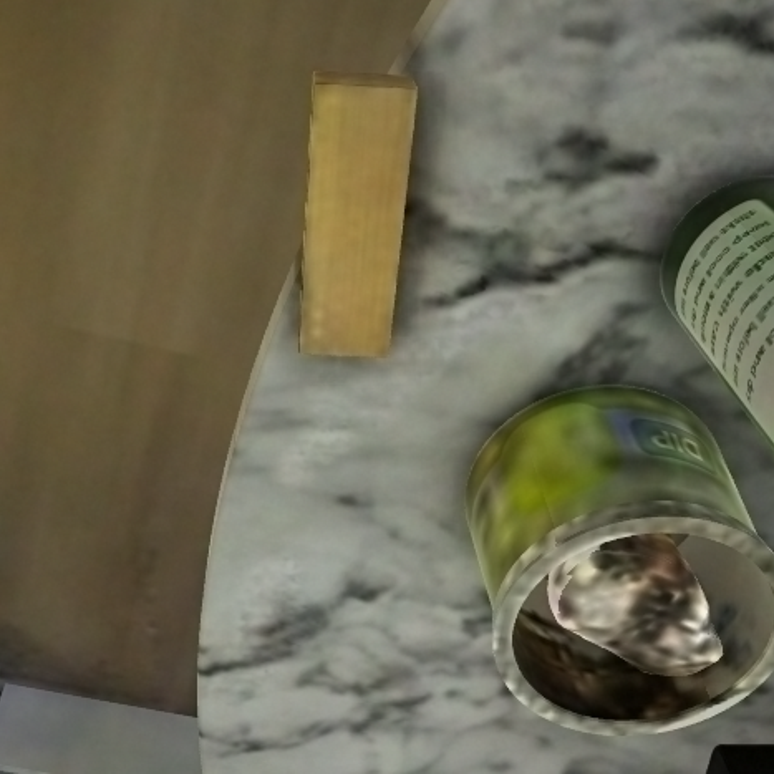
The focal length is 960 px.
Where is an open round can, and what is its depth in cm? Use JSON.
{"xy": [648, 544], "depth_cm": 25.9}
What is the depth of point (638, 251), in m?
0.269
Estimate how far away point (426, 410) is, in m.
0.295
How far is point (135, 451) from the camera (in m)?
1.205
